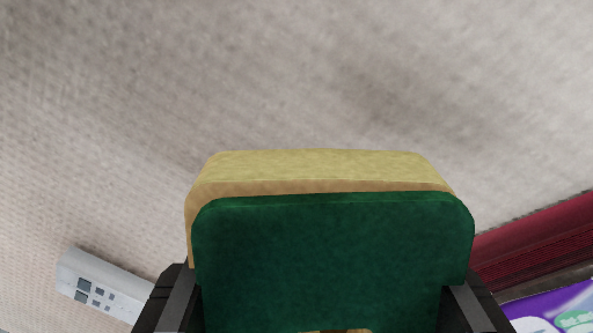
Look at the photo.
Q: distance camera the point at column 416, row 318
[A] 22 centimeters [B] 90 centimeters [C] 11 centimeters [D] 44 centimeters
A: C
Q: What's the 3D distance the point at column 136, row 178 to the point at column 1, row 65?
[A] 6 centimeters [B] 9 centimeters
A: B
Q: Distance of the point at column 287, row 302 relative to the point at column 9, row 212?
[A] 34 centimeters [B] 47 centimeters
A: A
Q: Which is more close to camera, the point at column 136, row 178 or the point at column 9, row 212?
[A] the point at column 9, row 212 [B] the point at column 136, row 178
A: B
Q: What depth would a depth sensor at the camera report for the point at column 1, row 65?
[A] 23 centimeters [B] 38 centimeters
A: A
